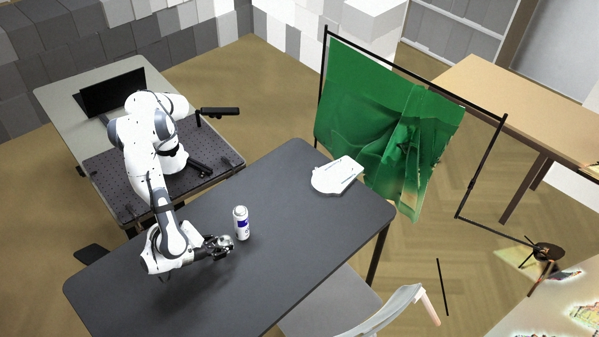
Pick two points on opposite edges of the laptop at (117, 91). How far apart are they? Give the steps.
Actual size ≈ 39.5 cm
Edge pixels: (79, 105), (145, 81)
Apparent size = √((145 − 79)² + (105 − 81)²) = 70 px
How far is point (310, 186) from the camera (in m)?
2.131
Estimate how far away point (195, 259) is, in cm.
168.2
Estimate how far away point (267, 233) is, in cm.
193.5
